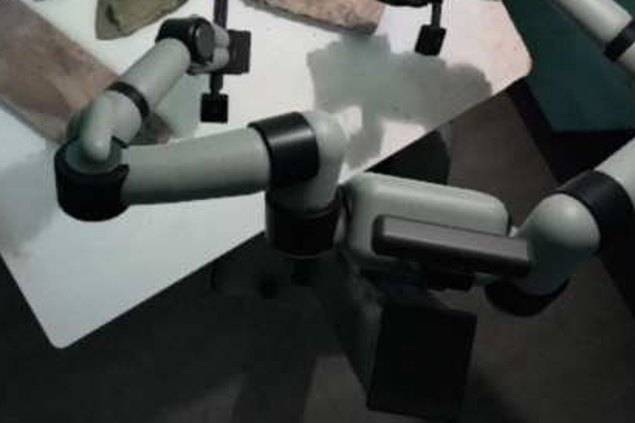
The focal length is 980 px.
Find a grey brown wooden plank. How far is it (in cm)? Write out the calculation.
Position in the image: (6, 65)
Opposite edges: (6, 103), (61, 31)
Size in pixels = √((61 − 6)² + (103 − 31)²) = 91 px
Actual size ≈ 14.9 cm
Depth = focal length × actual size ÷ size in pixels = 980 × 14.9 ÷ 91 = 160.5 cm
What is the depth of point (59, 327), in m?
1.614
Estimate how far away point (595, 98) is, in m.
2.030
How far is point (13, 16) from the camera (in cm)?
160.4
